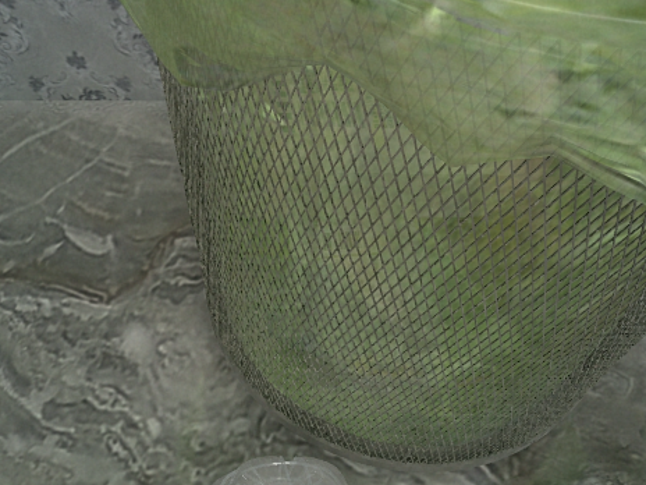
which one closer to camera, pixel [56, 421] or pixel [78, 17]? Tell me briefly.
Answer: Should be pixel [56, 421].
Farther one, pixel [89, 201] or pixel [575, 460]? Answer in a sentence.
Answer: Pixel [89, 201] is the farther one.
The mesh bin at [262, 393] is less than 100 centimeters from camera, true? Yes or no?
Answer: Yes
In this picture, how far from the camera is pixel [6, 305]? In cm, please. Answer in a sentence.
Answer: The depth is 41.4 centimeters.
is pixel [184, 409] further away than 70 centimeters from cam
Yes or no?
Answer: No
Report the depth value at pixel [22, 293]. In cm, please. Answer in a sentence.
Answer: I'd say 41.9 centimeters.
